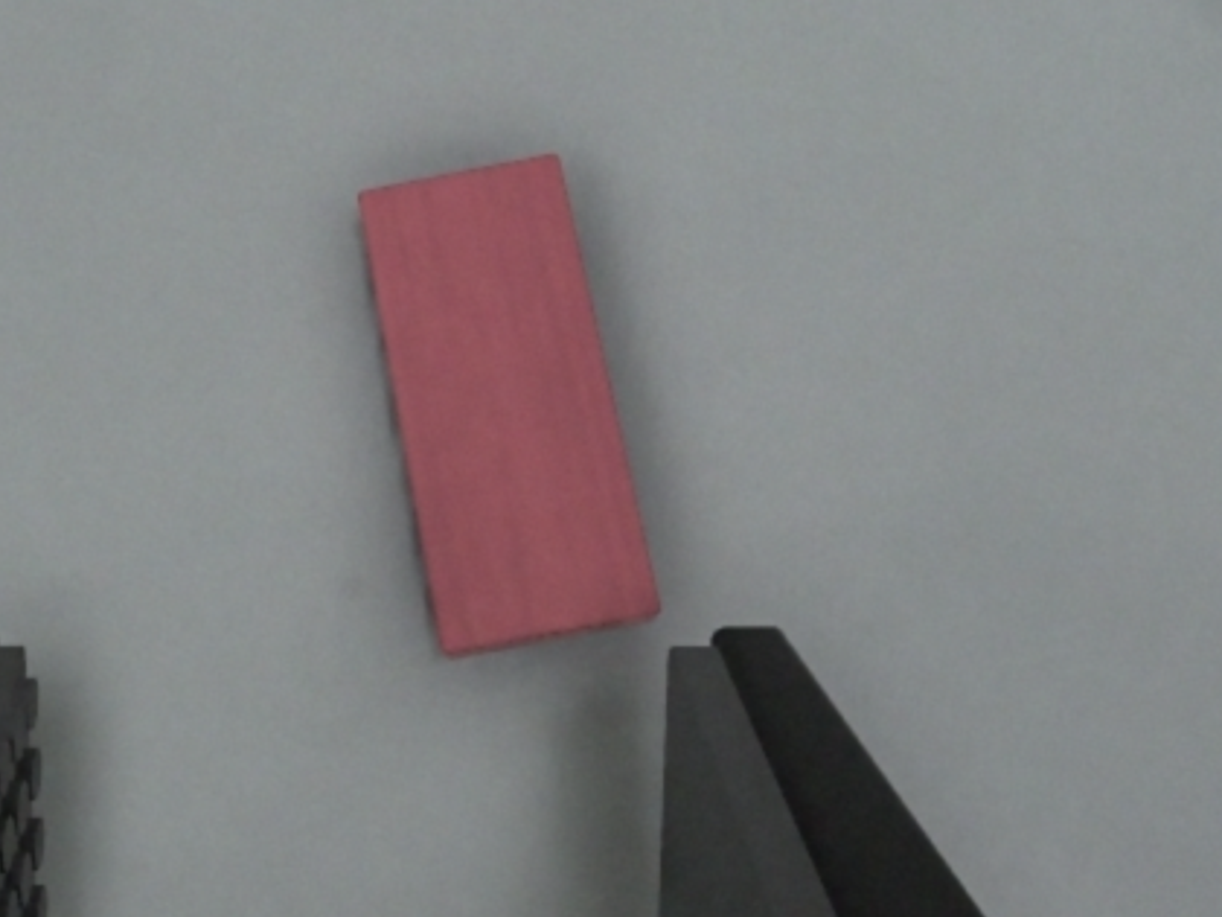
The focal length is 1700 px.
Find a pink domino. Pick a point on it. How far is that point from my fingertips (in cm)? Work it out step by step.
Where the fingertips would meet: pixel (354, 781), depth: about 11.1 cm
Pink domino: pixel (437, 263), depth: about 15.4 cm
Forward = object depth - fingertip depth = 15.4 - 11.1 = 4.3 cm
Right of the fingertips: about 0.7 cm
Down from the fingertips: about -3.3 cm
Straight-line distance = sqrt(forward^2 + right^2 + down^2) = sqrt(4.3^2 + 0.7^2 + (-3.3)^2) = 5.5 cm
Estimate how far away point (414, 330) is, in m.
0.152
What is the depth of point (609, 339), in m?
0.158
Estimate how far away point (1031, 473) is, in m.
0.151
